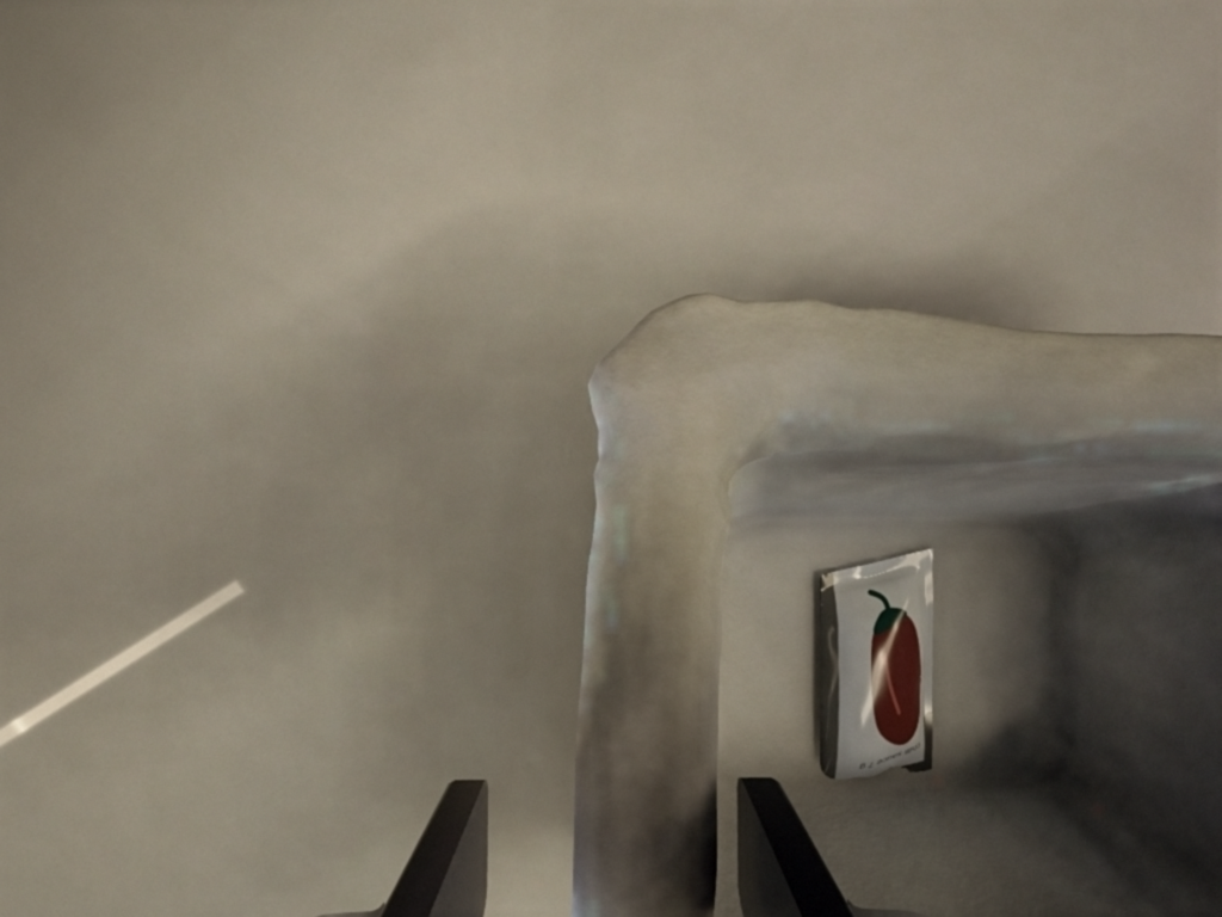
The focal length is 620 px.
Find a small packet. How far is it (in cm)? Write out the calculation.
Location: (856, 687)
Endpoints: (876, 561), (876, 774)
Span in pixels = 774 - 561 = 213 px
Real span ~ 6.0 cm
Distance = focal length * real span / span in pixels = 620 * 6.0 / 213 = 17.5 cm
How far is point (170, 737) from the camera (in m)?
0.157
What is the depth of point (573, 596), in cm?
17.4
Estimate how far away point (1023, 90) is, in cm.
19.6
